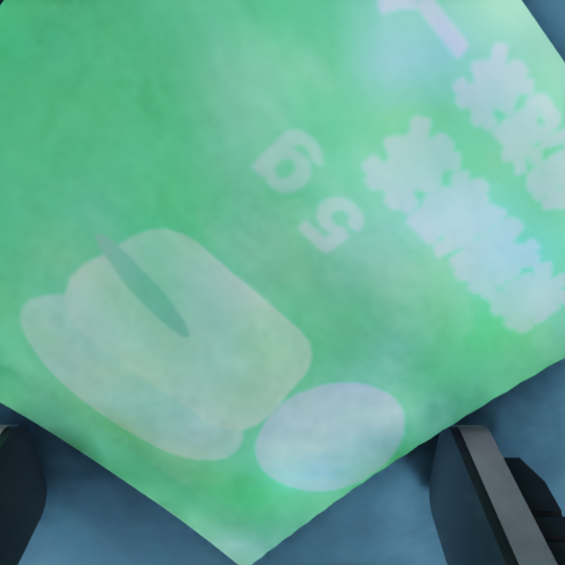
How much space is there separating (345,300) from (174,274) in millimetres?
24

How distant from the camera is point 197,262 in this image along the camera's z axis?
0.07 meters

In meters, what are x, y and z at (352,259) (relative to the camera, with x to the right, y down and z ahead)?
(0.010, -0.003, 0.067)

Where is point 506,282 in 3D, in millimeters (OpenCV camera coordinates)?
(31, 0, 69)

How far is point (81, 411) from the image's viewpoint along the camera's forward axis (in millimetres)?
84

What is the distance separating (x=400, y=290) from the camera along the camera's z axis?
2.70 inches

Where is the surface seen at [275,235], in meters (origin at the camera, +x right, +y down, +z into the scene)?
(-0.001, -0.006, 0.065)

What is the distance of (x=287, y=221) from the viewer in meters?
0.06

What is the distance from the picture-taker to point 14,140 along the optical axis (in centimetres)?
6.3

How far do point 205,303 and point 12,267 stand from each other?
0.03 metres

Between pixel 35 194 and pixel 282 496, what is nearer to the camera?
pixel 35 194

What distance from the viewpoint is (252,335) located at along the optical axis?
0.07m

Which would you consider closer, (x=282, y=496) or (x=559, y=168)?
(x=559, y=168)

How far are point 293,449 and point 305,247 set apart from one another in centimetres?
3.7

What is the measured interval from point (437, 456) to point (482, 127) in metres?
0.06

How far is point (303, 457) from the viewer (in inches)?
3.33

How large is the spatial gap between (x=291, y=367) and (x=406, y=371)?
18 mm

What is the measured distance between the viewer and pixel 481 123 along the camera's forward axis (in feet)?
0.20

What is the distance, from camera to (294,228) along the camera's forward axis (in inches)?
2.56
